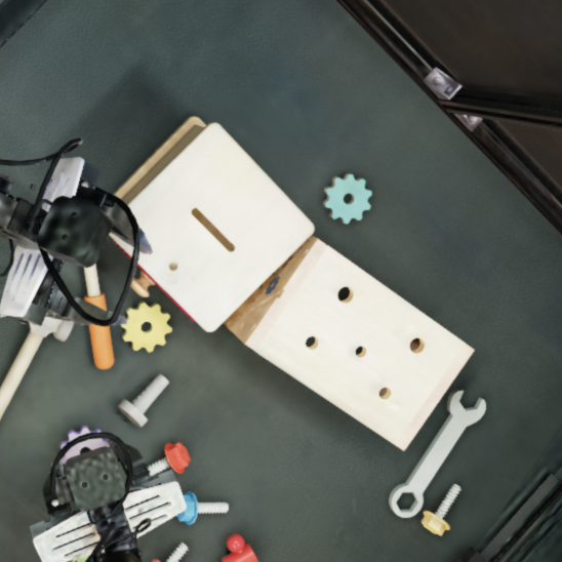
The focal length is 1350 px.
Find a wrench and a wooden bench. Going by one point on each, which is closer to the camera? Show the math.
Wrench: at (453, 430), depth ~ 152.0 cm
Wooden bench: at (287, 306), depth ~ 132.4 cm
Compare the depths: 132.4 < 152.0
Answer: wooden bench
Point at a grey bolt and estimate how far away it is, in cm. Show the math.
Pixel: (147, 397)
Edge pixels: (128, 417), (166, 379)
Size in the image = sqrt((166 - 128)**2 + (417 - 379)**2) = 54 px
Real size ~ 5.7 cm
Distance from the camera = focal length * real size / size in the image = 1350 * 5.7 / 54 = 142.5 cm
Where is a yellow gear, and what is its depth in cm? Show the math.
Pixel: (146, 311)
Edge pixels: (144, 347), (147, 305)
Size in the image = sqrt((147 - 144)**2 + (347 - 305)**2) = 42 px
Real size ~ 4.5 cm
Distance from the camera = focal length * real size / size in the image = 1350 * 4.5 / 42 = 144.6 cm
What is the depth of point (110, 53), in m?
1.37
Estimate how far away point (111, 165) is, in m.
1.39
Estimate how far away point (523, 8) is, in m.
1.09
